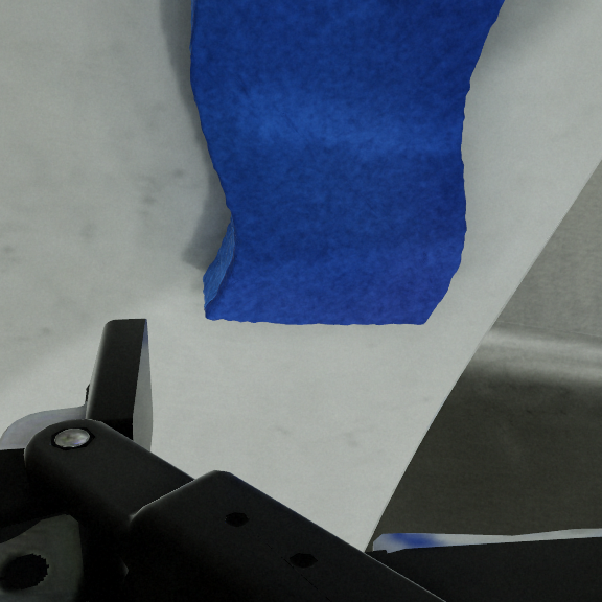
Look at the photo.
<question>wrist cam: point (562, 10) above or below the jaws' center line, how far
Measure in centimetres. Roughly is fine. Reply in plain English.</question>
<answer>Approximately 5 cm up.</answer>
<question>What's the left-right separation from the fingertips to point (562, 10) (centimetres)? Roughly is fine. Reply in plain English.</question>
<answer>Approximately 6 cm to the right.</answer>
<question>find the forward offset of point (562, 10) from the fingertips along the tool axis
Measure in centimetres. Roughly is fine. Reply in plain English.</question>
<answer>10 cm.</answer>
